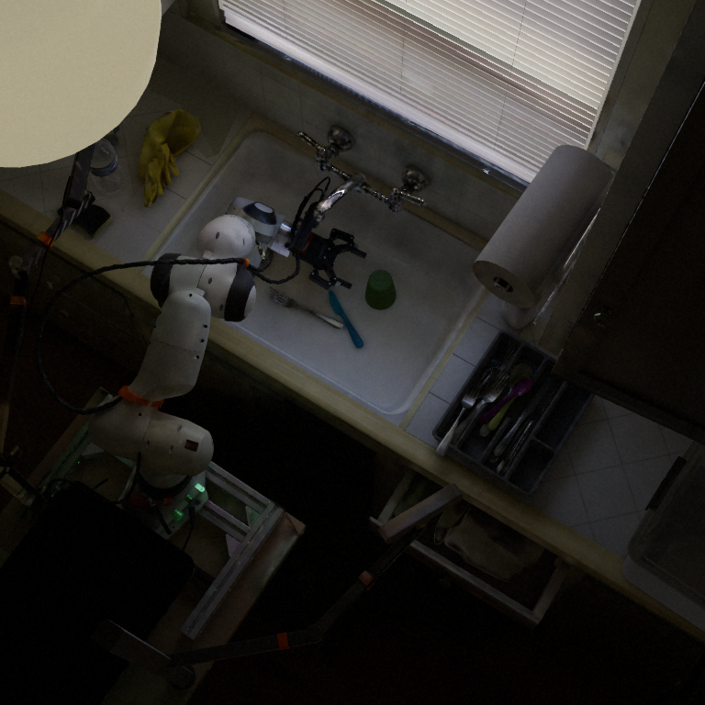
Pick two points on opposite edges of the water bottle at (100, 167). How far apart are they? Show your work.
Physical size ≈ 6.9 cm
Endpoints: (91, 172), (118, 161)
Apparent size = √((118 − 91)² + (172 − 161)²) = 29 px
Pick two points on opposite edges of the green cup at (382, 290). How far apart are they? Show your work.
Physical size ≈ 7.3 cm
Endpoints: (366, 290), (395, 290)
Apparent size = 395 − 366 = 29 px
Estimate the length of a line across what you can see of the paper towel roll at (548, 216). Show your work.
Physical size ≈ 30.8 cm
Endpoints: (495, 295), (592, 154)
Apparent size = √((592 − 495)² + (295 − 154)²) = 171 px
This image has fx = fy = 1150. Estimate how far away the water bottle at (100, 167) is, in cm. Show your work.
Depth = focal length × physical size ÷ apparent size = 1150 × 6.9 ÷ 29 = 273.6 cm
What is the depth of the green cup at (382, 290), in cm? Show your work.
Depth = focal length × physical size ÷ apparent size = 1150 × 7.3 ÷ 29 = 289.5 cm
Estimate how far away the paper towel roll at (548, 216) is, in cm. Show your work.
Depth = focal length × physical size ÷ apparent size = 1150 × 30.8 ÷ 171 = 207.1 cm
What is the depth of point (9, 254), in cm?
306.9
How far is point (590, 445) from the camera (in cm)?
256.5
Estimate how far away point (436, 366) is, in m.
2.652
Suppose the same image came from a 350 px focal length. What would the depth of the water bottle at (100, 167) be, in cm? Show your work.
Depth = focal length × physical size ÷ apparent size = 350 × 6.9 ÷ 29 = 83.3 cm
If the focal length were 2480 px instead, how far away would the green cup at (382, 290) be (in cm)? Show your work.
Depth = focal length × physical size ÷ apparent size = 2480 × 7.3 ÷ 29 = 624.3 cm
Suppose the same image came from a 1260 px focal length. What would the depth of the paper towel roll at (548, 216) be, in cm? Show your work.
Depth = focal length × physical size ÷ apparent size = 1260 × 30.8 ÷ 171 = 226.9 cm
